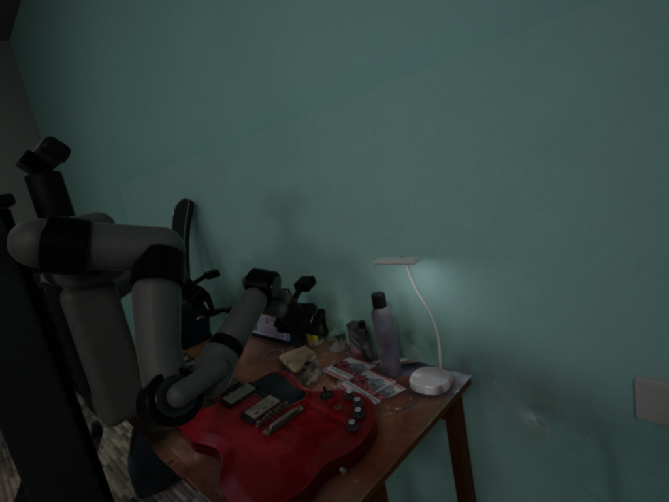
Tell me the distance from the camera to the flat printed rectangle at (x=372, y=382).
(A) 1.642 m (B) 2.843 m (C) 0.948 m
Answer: C
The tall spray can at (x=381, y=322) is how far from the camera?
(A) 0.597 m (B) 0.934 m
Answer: B
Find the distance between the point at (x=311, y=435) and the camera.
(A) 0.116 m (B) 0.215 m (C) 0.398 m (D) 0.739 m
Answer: D
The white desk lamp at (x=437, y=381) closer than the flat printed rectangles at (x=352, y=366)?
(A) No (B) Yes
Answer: B
